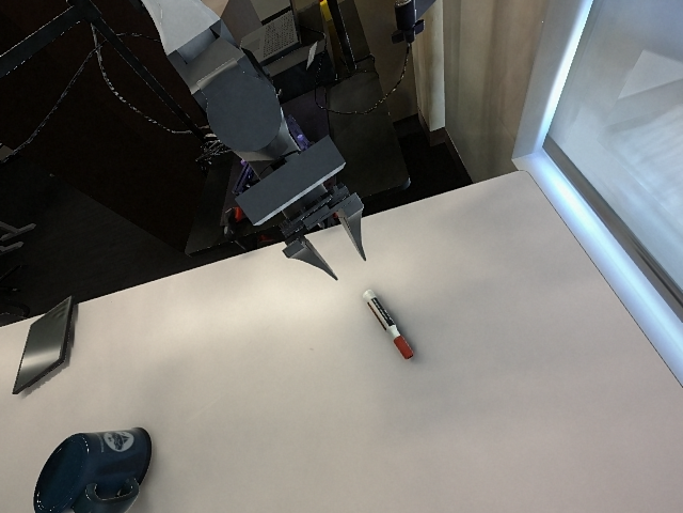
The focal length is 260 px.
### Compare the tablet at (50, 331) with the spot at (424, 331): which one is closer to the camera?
the spot at (424, 331)

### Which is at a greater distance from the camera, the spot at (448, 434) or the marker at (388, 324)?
the marker at (388, 324)

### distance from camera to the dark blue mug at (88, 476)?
35.9 cm

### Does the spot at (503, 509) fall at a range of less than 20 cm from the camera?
no

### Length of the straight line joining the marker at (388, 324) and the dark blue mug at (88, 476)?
46.2 cm

